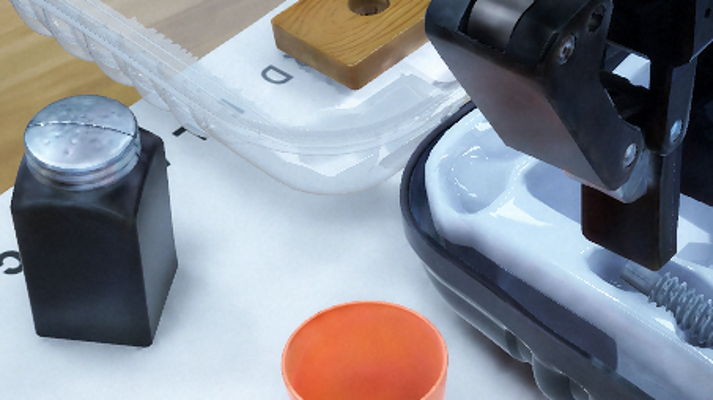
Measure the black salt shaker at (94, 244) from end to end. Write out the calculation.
Actual size ≈ 7.2 cm
Opposite edges: (78, 94), (106, 343)
Apparent size = √((106 − 78)² + (343 − 94)²) = 251 px
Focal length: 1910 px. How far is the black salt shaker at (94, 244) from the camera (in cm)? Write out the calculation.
Distance from the camera = focal length × actual size ÷ apparent size = 1910 × 7.2 ÷ 251 = 54.8 cm
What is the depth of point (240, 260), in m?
0.563
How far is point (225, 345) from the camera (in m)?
0.540
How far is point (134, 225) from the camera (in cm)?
50.6
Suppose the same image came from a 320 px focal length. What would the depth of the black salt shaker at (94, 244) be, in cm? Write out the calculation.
Distance from the camera = focal length × actual size ÷ apparent size = 320 × 7.2 ÷ 251 = 9.2 cm
